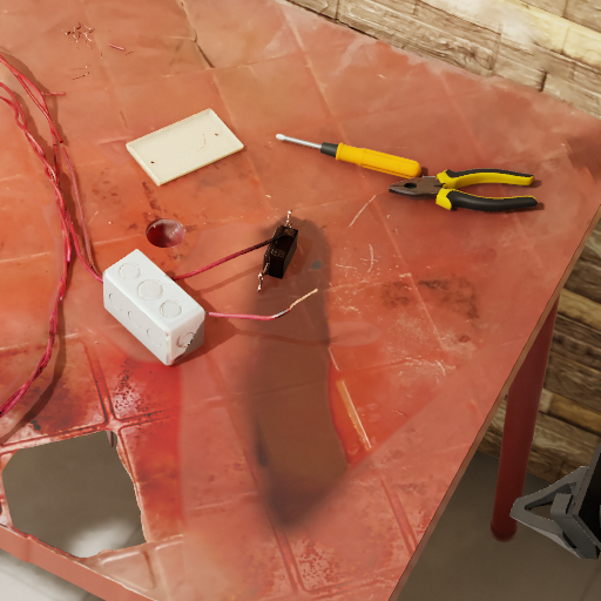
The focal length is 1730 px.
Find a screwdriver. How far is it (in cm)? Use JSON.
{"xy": [402, 167], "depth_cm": 193.1}
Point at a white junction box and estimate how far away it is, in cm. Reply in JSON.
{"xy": [154, 326], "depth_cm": 172.3}
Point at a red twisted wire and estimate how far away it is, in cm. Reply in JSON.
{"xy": [45, 107], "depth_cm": 195.2}
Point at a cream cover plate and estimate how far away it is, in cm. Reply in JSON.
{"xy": [164, 149], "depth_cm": 194.4}
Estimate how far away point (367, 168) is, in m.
1.945
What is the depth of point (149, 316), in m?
1.720
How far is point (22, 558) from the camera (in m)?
1.646
